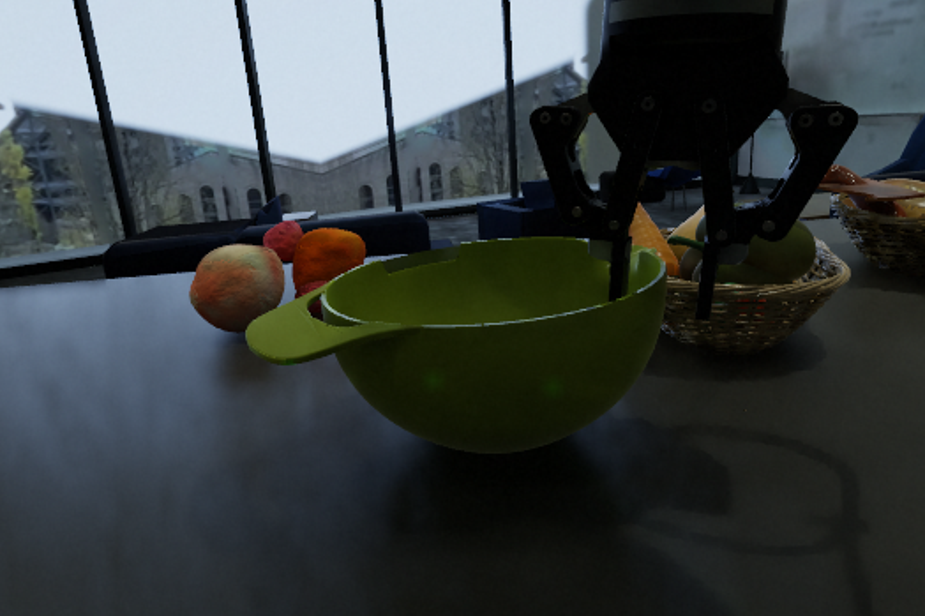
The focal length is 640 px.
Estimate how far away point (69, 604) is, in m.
0.27
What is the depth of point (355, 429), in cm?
39.5
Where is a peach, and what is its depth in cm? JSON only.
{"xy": [223, 297], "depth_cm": 56.1}
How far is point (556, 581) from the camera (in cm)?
25.4
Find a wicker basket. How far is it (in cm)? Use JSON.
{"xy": [895, 242], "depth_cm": 57.8}
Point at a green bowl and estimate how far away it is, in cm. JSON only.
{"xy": [514, 318], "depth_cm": 44.2}
